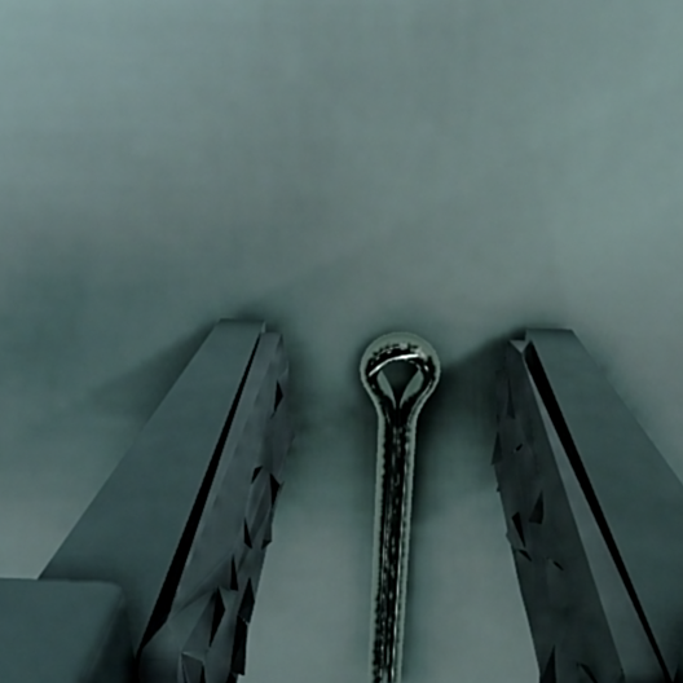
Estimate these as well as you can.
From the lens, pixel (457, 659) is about 9.5 cm away.
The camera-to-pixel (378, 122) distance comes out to 6.2 cm.
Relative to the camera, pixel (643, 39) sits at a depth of 5.8 cm.
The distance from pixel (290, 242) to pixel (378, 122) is 1.4 cm.
